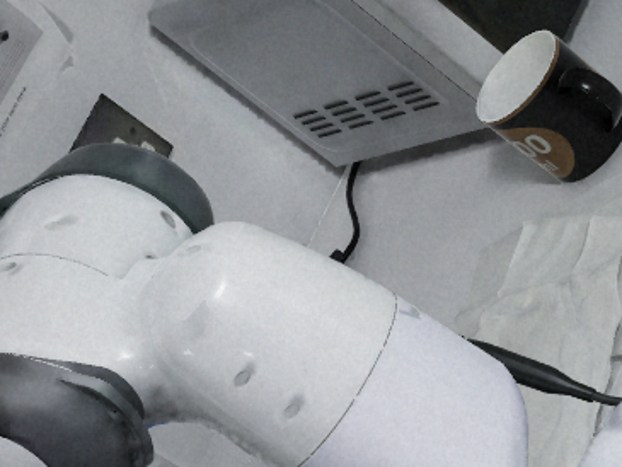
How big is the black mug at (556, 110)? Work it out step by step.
True span ≈ 12.5 cm
Edges: (498, 61), (611, 156)
Span in the image = √((611 − 498)² + (156 − 61)²) = 148 px
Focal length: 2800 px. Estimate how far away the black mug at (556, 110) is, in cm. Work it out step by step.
Depth = focal length × true span ÷ span in the image = 2800 × 12.5 ÷ 148 = 236.5 cm
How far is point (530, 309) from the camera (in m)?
2.148
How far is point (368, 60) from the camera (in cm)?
237.2
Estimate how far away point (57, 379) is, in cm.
139.3
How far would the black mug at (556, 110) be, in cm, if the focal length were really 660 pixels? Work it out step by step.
Depth = focal length × true span ÷ span in the image = 660 × 12.5 ÷ 148 = 55.7 cm
